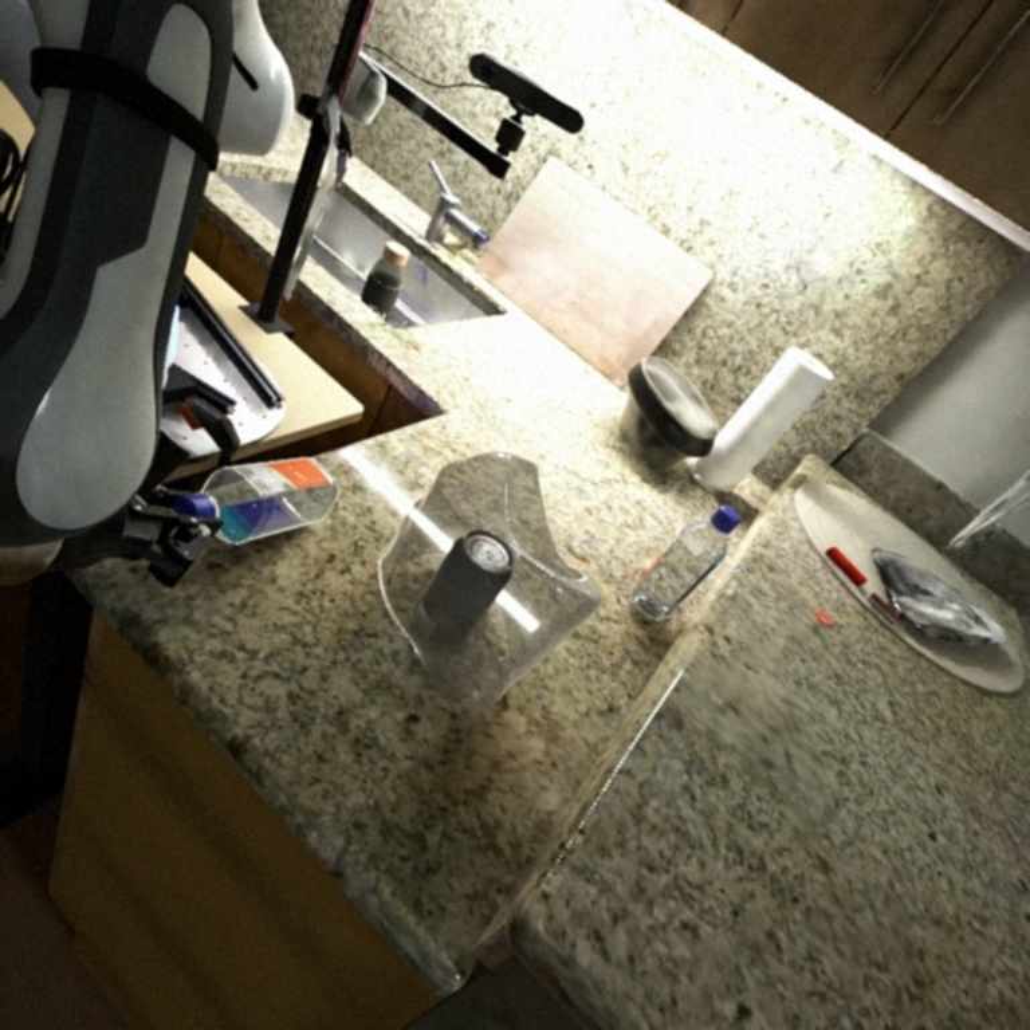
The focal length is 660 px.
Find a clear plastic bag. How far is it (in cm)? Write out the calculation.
Location: (443, 574)
Edges: (434, 481), (529, 669)
Span in the image = sqrt((529 - 434)^2 + (669 - 481)^2) = 211 px
Real span ≈ 19.7 cm
Distance = focal length * real span / span in the image = 660 * 19.7 / 211 = 61.6 cm
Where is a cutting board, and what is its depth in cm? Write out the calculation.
Location: (559, 259)
Edges: (513, 208), (668, 332)
Span in the image = sqrt((668 - 513)^2 + (332 - 208)^2) = 198 px
Real span ≈ 45.7 cm
Distance = focal length * real span / span in the image = 660 * 45.7 / 198 = 152.3 cm
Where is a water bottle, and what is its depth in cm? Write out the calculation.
Location: (259, 512)
Edges: (261, 462), (280, 532)
Span in the image = sqrt((280 - 261)^2 + (532 - 462)^2) = 73 px
Real span ≈ 6.9 cm
Distance = focal length * real span / span in the image = 660 * 6.9 / 73 = 62.4 cm
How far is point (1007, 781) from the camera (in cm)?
79.8
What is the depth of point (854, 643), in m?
0.866
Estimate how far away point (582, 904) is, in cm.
43.0
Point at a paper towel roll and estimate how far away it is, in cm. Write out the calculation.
Location: (734, 455)
Edges: (702, 489), (814, 359)
Span in the image = sqrt((814 - 702)^2 + (489 - 359)^2) = 172 px
Real span ≈ 30.1 cm
Distance = focal length * real span / span in the image = 660 * 30.1 / 172 = 115.5 cm
